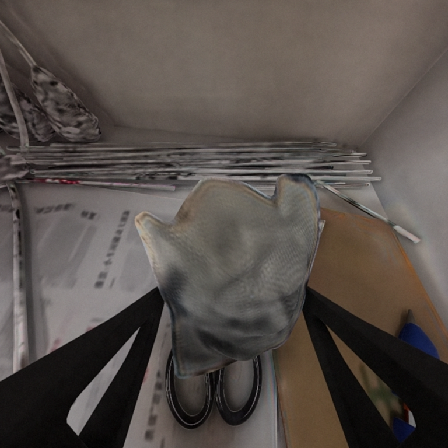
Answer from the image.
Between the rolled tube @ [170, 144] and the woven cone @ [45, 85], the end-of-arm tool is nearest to the rolled tube.
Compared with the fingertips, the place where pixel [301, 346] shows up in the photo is lower.
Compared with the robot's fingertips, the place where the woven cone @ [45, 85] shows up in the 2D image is higher.
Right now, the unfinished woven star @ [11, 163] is 36.5 cm from the gripper tips.
